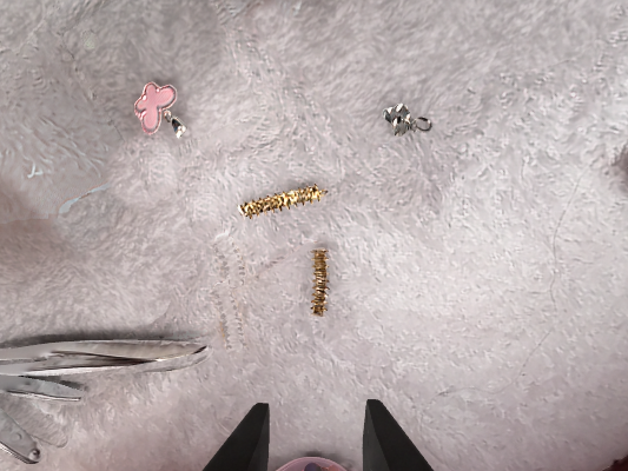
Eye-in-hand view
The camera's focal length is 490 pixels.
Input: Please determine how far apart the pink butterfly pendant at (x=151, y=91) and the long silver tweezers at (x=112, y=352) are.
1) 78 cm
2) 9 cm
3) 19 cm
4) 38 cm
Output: 2) 9 cm
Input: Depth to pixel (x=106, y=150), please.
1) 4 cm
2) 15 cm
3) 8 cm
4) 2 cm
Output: 2) 15 cm
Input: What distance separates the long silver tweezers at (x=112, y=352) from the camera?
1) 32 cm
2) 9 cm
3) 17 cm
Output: 3) 17 cm
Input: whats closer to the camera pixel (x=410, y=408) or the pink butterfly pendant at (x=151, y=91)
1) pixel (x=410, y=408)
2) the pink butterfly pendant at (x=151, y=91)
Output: 2) the pink butterfly pendant at (x=151, y=91)
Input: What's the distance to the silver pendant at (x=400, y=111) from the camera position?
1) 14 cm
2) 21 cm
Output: 1) 14 cm
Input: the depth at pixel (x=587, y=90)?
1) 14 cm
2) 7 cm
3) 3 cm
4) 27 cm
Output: 1) 14 cm
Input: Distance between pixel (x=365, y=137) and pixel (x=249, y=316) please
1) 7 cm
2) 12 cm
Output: 1) 7 cm
